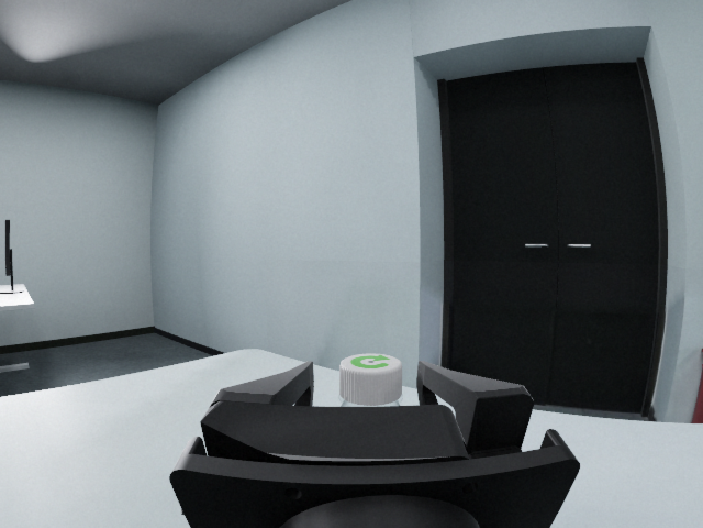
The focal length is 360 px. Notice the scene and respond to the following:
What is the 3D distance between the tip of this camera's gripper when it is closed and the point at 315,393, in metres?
0.551

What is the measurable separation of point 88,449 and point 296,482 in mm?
533

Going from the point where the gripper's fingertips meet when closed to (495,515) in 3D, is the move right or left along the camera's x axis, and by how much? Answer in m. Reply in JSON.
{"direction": "right", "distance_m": 0.030}

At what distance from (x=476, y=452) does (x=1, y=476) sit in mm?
557

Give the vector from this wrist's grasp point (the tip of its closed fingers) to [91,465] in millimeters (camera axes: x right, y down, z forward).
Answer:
(-354, 215, 173)

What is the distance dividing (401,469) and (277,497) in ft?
0.095

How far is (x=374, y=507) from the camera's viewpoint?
0.217 ft

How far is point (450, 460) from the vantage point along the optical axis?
74 mm

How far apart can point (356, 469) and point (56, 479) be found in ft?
1.609

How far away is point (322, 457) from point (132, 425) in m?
0.577

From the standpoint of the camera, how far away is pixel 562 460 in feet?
0.225

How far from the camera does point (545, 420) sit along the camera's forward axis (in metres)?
0.506

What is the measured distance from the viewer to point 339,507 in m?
0.068

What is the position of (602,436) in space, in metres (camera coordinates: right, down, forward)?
(0.383, 0.262, 0.421)

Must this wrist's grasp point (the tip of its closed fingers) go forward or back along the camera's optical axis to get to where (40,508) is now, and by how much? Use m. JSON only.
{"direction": "forward", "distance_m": 0.060}

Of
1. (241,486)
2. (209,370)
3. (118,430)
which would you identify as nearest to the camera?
(241,486)

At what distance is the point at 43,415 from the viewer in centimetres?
44.1

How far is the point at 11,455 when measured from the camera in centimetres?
30.3

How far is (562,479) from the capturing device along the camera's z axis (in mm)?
70

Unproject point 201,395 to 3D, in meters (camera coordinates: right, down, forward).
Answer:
(-0.292, 0.256, 0.639)

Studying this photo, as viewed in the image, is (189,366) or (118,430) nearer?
(118,430)

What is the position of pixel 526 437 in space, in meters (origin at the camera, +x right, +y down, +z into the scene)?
(0.264, 0.261, 0.464)

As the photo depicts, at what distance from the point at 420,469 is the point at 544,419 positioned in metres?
0.575

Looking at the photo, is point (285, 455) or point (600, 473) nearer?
point (285, 455)

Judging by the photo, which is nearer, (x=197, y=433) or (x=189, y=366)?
(x=197, y=433)

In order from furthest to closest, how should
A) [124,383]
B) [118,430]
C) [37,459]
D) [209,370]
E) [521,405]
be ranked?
[209,370]
[124,383]
[118,430]
[37,459]
[521,405]

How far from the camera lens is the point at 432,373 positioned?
144 millimetres
